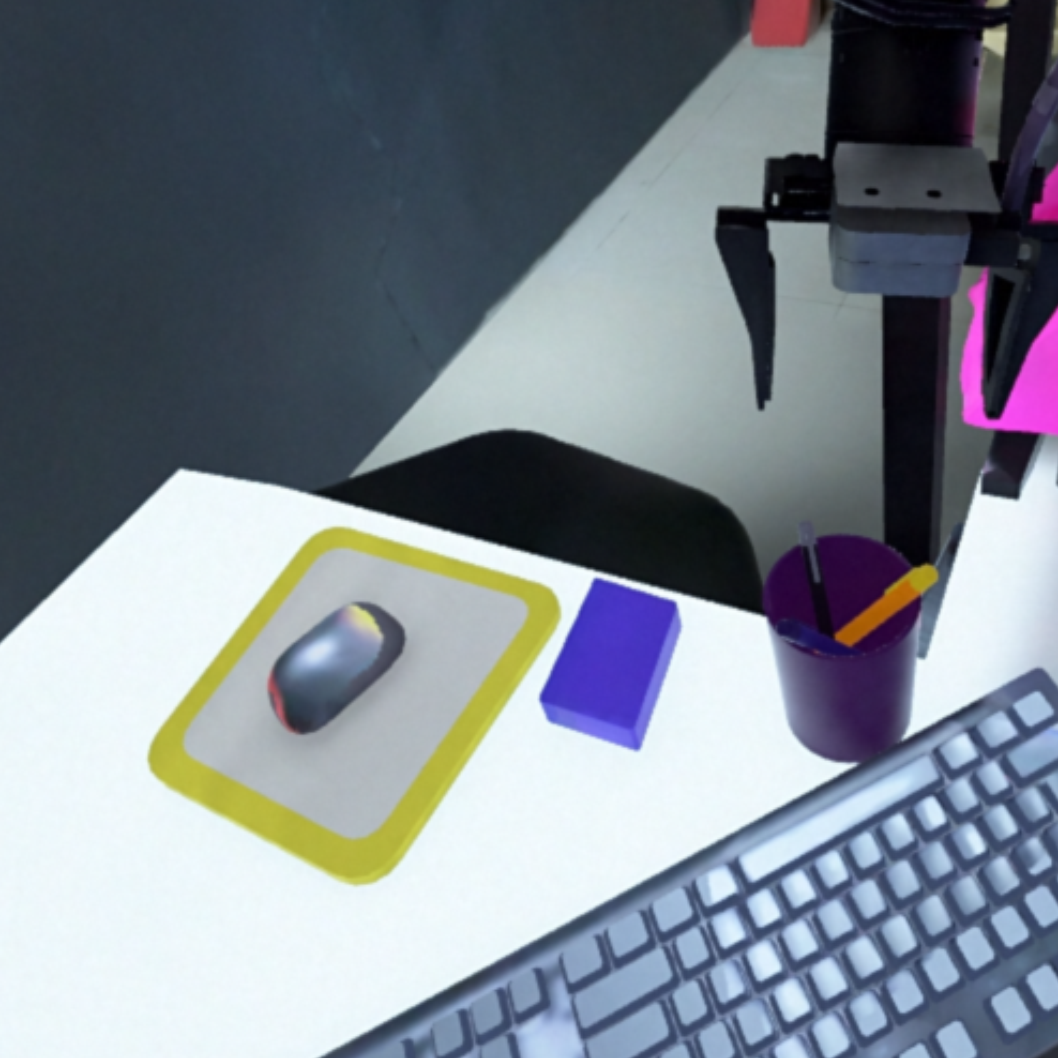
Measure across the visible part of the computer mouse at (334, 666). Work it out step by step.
Physical span ≈ 5.1 cm
Edges: (306, 633), (359, 695)
Span in pixels = sqrt((359 - 306)^2 + (695 - 633)^2) = 82 px
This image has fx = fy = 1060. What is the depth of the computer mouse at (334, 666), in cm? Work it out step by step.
Depth = focal length * physical span / span in pixels = 1060 * 5.1 / 82 = 65.9 cm
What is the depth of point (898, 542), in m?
1.26
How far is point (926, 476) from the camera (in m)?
1.17
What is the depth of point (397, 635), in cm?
65.7
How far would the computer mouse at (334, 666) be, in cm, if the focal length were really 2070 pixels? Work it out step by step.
Depth = focal length * physical span / span in pixels = 2070 * 5.1 / 82 = 128.7 cm
